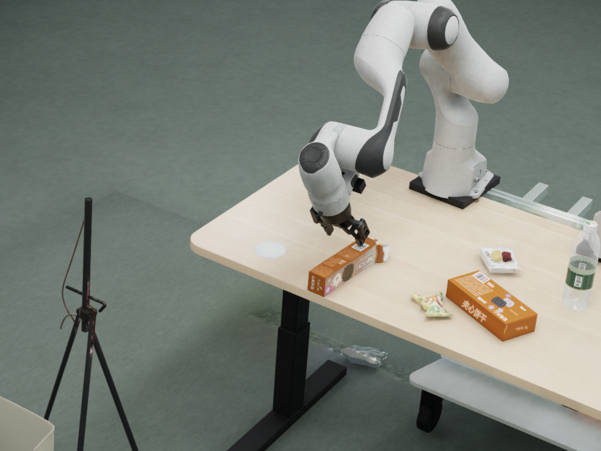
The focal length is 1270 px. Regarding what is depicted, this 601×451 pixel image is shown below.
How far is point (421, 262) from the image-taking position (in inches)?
123.79

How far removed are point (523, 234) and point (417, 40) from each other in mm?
633

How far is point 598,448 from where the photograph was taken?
338.4 cm

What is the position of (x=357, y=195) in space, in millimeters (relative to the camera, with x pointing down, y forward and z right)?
(-80, 3423, 152)

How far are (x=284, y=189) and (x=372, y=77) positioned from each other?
645mm

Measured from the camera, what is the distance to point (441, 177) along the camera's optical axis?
339.6cm

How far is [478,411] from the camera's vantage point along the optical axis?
3504 mm

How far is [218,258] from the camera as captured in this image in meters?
3.118

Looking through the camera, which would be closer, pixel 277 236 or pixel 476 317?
pixel 476 317

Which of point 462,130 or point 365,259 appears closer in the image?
point 365,259

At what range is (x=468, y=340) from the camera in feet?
9.389

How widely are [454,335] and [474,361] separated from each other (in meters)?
0.095

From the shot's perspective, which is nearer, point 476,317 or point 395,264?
point 476,317

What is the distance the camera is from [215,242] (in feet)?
10.374

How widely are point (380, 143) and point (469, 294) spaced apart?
43.3cm

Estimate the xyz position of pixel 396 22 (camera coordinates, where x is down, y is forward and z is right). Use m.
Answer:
(-0.461, 2.889, 0.218)

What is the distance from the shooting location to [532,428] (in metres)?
3.440
